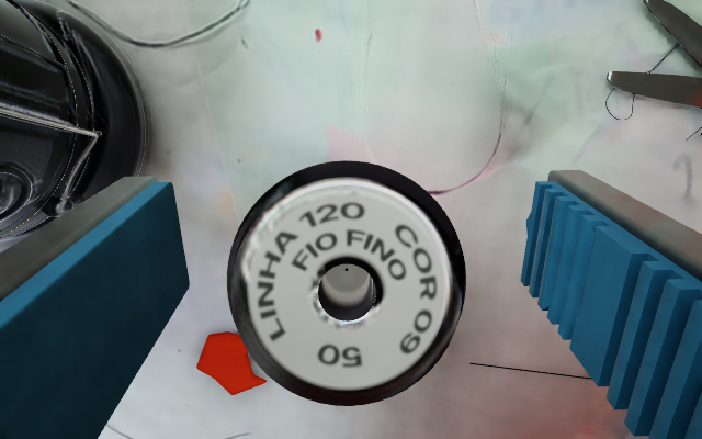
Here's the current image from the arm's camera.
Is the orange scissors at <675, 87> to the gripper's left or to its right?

I'd say right.

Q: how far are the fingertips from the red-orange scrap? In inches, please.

About 4.5 inches from the red-orange scrap.

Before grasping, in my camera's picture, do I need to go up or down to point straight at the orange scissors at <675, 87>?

Go up to aim at the orange scissors at <675, 87>.

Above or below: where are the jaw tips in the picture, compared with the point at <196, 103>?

In the picture, the jaw tips are below the point at <196, 103>.

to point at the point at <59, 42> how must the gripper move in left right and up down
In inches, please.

Just 3.6 inches left and 1.3 inches up.

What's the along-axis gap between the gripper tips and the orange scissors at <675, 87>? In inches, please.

It's 3.9 inches.

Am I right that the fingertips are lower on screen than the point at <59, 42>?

Yes.

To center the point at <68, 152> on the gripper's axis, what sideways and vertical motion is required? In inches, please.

Approximately 3.4 inches left and 0.0 inches up.

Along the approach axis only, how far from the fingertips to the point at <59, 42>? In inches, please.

Approx. 3.1 inches.

